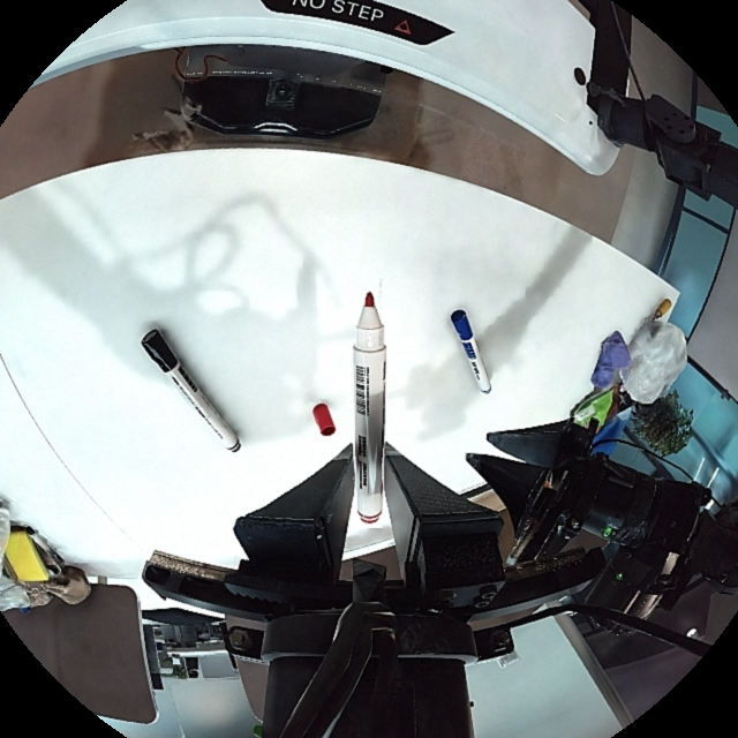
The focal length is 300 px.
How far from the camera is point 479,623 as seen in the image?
465mm

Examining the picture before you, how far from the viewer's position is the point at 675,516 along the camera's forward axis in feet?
0.364

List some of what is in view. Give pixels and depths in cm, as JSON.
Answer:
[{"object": "whitish plastic bag", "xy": [659, 364], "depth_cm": 46.2}, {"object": "purple cloth", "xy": [617, 345], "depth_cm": 46.6}, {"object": "potted plant", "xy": [654, 430], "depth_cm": 57.4}, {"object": "marker", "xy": [373, 438], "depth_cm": 14.2}]

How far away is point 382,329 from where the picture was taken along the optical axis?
12.4 cm

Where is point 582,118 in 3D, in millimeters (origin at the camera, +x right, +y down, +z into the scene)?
(222, -260, 181)

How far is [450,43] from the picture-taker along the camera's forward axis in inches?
4.85

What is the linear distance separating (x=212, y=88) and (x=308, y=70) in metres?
0.229

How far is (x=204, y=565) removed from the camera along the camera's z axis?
0.276ft

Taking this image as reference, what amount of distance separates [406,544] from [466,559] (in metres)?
0.028

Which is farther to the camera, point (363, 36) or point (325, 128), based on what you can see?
point (325, 128)

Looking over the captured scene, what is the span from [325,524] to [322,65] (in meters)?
0.751

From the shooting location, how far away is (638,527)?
5.04 inches

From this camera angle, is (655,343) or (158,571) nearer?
(158,571)

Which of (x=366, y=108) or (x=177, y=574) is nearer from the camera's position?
(x=177, y=574)

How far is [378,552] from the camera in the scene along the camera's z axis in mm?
599

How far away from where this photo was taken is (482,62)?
0.137 meters

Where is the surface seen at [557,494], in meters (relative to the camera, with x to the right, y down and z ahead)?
(0.133, 0.088, 0.173)

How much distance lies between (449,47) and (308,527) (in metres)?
0.294
